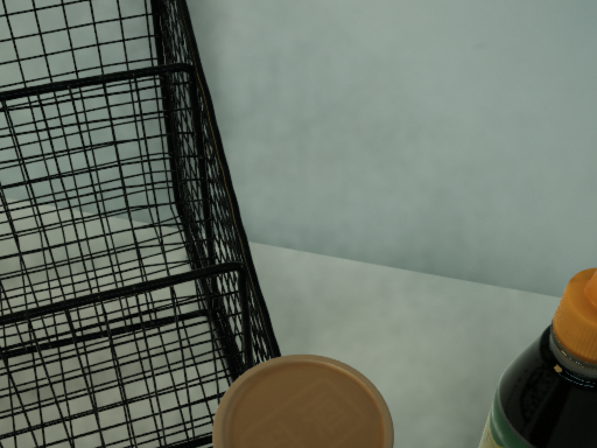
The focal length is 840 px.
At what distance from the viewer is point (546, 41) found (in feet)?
1.27

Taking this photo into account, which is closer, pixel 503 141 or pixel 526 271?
pixel 503 141

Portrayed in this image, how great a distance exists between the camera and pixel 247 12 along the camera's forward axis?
0.41 m

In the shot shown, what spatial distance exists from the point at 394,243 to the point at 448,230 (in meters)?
0.04

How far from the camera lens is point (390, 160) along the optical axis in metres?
0.46

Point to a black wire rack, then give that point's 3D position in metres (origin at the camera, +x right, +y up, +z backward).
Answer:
[210, 270], at (-0.032, -0.017, -0.308)

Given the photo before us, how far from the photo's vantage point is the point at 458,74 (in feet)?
1.35

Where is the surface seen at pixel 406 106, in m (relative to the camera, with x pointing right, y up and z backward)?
(0.056, 0.060, -0.432)

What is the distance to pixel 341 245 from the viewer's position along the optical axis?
51.6 centimetres

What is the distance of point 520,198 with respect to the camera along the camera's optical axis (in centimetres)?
45.7

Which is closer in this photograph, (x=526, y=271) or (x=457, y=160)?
(x=457, y=160)

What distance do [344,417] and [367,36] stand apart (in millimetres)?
290

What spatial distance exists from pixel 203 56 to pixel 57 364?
0.19m

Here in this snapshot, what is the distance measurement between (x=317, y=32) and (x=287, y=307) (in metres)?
0.17

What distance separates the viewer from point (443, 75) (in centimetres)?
41.3

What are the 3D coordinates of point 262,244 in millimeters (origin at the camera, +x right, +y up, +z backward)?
(-23, -13, -530)

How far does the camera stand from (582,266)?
48.1cm

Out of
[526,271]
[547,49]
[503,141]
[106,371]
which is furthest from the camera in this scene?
[526,271]
